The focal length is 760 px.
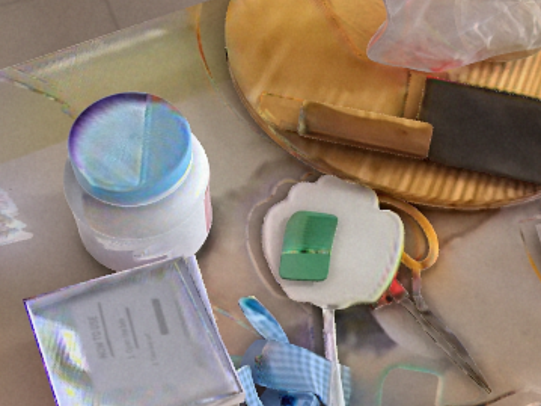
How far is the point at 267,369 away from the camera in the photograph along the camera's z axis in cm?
58.6

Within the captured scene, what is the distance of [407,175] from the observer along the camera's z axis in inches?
27.73

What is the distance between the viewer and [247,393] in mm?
570

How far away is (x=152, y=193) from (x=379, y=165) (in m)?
0.232

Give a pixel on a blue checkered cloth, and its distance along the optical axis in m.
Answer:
(278, 356), 0.592 m

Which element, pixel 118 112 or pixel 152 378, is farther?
pixel 118 112

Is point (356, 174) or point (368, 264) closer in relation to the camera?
point (368, 264)

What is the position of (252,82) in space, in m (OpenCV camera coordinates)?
(-0.018, -0.119, 0.760)

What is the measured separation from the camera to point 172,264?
59.6 cm

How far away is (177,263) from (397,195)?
0.739 ft

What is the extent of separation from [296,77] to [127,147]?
0.779 ft

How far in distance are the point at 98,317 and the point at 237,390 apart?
12.0 centimetres

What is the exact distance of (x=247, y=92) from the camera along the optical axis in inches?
29.64

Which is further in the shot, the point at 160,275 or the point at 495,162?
the point at 495,162

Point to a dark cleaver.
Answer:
[501, 127]

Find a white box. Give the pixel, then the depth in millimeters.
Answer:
[143,362], 555 millimeters

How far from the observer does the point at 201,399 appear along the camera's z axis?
1.769 ft

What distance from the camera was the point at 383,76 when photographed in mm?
767

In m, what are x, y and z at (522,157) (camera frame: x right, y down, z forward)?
(0.236, -0.042, 0.712)

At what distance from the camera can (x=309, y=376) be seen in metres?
0.591
